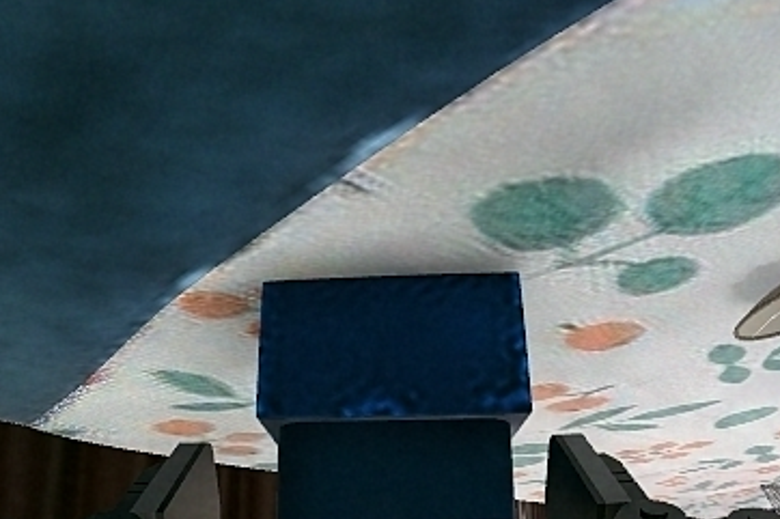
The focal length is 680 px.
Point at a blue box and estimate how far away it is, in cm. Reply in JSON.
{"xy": [395, 433], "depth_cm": 15.4}
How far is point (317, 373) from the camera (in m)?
0.16
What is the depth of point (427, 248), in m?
0.15
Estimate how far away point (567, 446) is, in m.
0.14
